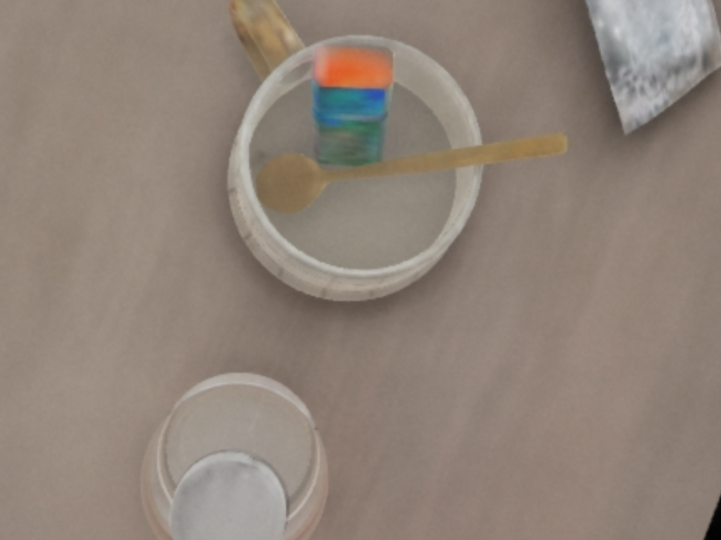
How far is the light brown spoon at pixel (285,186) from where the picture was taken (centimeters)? ~48.2 cm
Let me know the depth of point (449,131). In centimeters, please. ~46.4 cm
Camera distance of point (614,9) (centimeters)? ~48.0 cm
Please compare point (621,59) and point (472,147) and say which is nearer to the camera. point (472,147)
